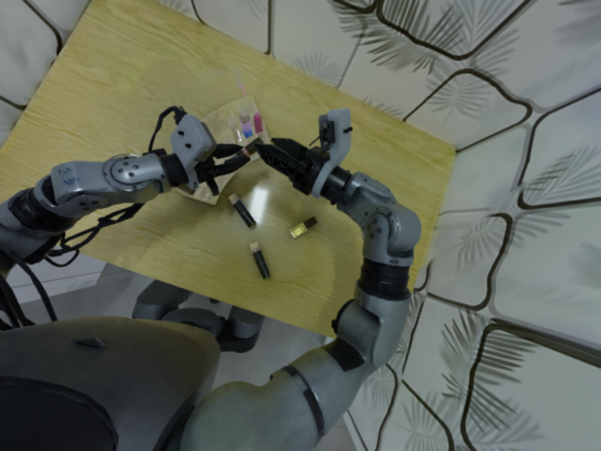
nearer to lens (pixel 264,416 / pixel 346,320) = Pixel 264,416
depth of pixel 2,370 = 5.8 inches
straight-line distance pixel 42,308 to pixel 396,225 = 66.2 inches
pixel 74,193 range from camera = 9.6 inches
